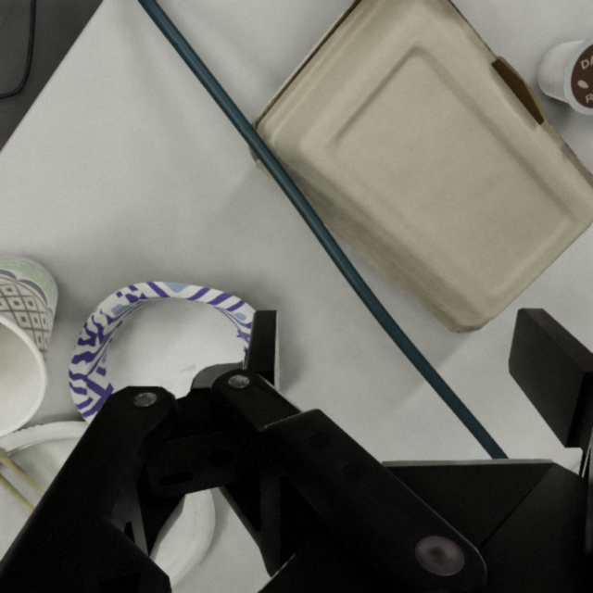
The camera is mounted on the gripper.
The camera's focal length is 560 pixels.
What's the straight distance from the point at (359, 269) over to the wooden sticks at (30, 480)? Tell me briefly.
The distance is about 317 millimeters.
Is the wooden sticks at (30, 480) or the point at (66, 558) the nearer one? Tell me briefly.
Going with the point at (66, 558).
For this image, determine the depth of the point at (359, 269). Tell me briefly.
Somewhere near 448 millimeters.
